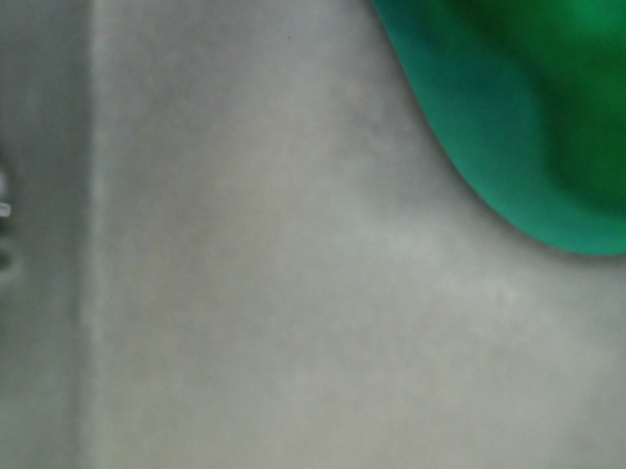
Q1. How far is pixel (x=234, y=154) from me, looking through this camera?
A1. Approximately 299 millimeters.

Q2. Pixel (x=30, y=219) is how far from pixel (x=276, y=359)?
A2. Straight line: 54 millimeters.

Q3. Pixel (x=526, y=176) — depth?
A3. 281 millimeters from the camera.

